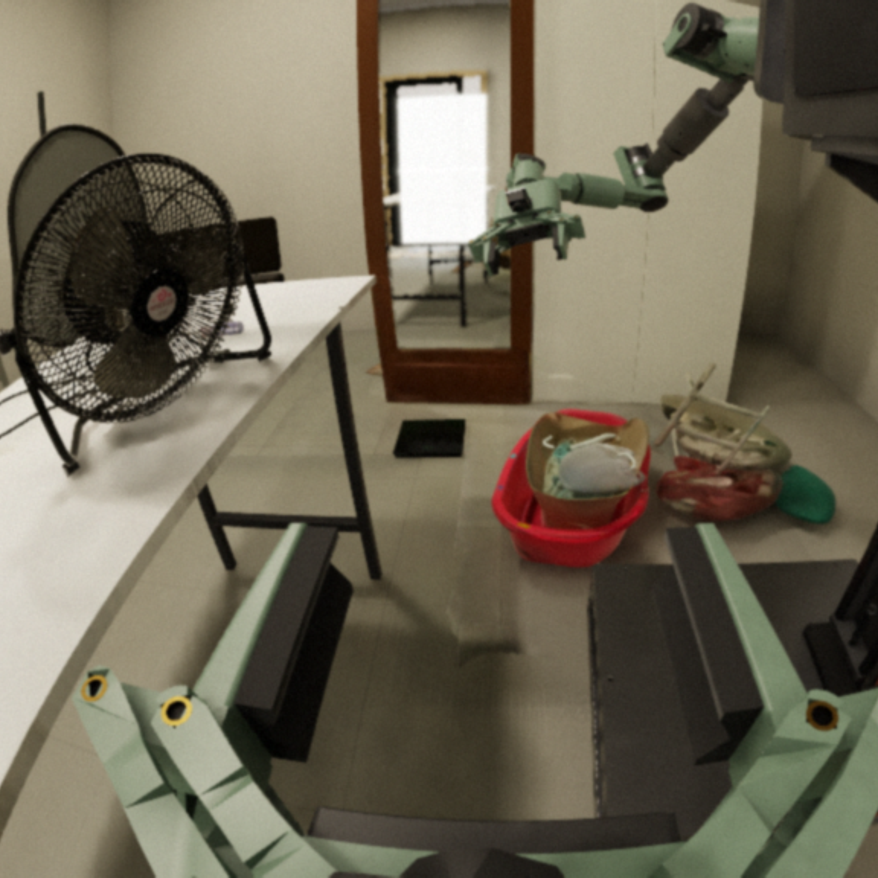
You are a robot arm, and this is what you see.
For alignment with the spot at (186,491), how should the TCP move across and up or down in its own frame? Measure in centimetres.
left: 30 cm, then down: 17 cm

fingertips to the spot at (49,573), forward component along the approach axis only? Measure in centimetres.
11 cm

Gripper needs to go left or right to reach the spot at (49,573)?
left

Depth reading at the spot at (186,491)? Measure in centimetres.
43 cm

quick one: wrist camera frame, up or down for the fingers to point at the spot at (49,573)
down

